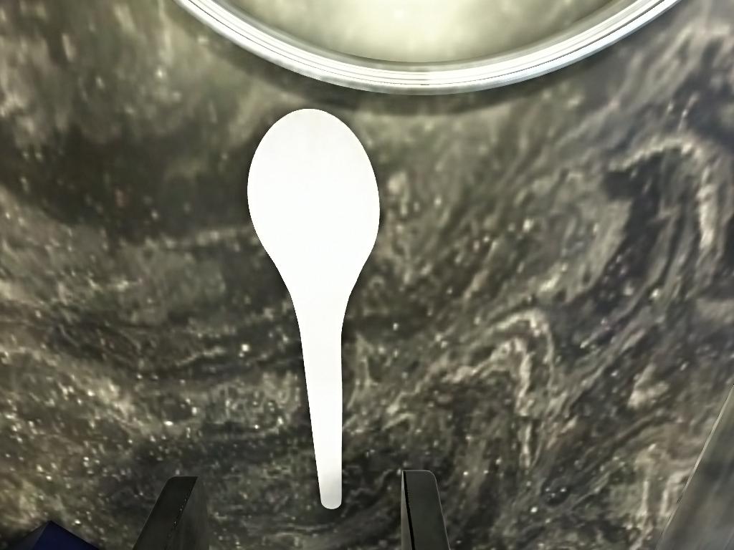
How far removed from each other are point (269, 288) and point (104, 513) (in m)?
0.12

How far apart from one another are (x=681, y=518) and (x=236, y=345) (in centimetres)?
175.7

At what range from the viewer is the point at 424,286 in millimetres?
162

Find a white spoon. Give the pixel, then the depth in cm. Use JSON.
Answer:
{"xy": [335, 190], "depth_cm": 14.5}

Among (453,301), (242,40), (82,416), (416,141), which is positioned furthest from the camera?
(82,416)

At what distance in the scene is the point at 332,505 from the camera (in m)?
0.20

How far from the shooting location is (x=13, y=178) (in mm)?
147

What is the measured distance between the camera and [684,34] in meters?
0.13

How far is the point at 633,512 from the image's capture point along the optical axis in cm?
21.0

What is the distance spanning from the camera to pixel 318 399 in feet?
0.57

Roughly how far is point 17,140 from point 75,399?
0.288 feet

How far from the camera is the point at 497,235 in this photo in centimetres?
15.5

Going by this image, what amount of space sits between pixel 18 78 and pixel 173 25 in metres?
0.04

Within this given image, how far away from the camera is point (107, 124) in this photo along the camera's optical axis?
5.50 inches

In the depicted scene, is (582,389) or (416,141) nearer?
(416,141)

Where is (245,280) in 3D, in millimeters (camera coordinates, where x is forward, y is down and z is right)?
(161, 2, -36)

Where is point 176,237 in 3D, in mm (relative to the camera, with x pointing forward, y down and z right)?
(155, -11, -54)

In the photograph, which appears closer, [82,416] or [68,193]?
[68,193]
